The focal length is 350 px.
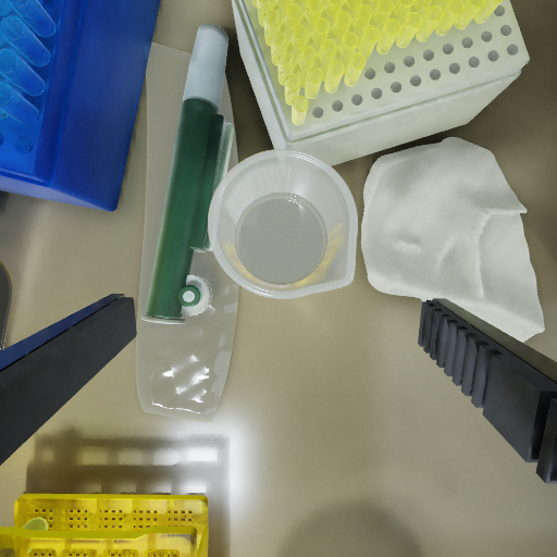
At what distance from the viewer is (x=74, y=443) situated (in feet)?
0.669

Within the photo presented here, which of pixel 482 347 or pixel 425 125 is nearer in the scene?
pixel 482 347

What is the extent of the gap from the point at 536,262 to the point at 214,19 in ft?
0.791

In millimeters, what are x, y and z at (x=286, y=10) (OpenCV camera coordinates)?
(3, -109, 143)

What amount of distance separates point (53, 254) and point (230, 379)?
127mm

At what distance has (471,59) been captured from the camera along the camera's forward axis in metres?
0.158

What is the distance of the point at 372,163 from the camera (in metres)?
0.209

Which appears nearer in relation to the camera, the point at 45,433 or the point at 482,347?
the point at 482,347

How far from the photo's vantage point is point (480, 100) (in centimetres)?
17.9

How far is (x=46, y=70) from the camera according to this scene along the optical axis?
0.464ft

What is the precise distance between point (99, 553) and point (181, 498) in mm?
44

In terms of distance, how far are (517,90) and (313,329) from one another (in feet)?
0.618

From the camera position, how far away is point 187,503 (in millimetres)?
200

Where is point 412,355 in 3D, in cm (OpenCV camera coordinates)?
(7.9, 4.5, 20.7)

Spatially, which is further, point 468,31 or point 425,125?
point 425,125

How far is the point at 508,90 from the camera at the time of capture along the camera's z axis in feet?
0.691

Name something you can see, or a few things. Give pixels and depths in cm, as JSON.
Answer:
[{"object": "small plastic beaker", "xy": [275, 209], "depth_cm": 19.6}, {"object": "white tissue", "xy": [459, 213], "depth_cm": 20.0}, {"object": "green pipette pump", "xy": [213, 147], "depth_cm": 19.1}]

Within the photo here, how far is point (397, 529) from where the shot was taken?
0.673 ft
